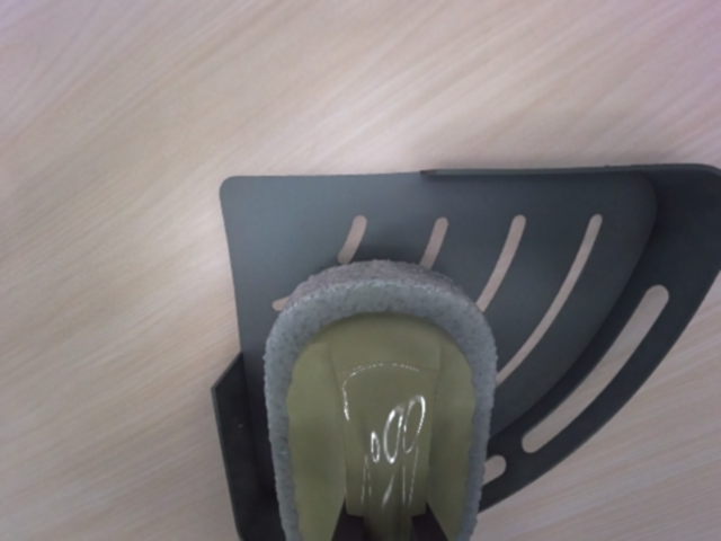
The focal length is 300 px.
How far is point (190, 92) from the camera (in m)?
0.140
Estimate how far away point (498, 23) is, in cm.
13.1
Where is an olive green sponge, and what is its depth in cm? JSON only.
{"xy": [375, 437], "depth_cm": 7.5}
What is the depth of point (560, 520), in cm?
22.1
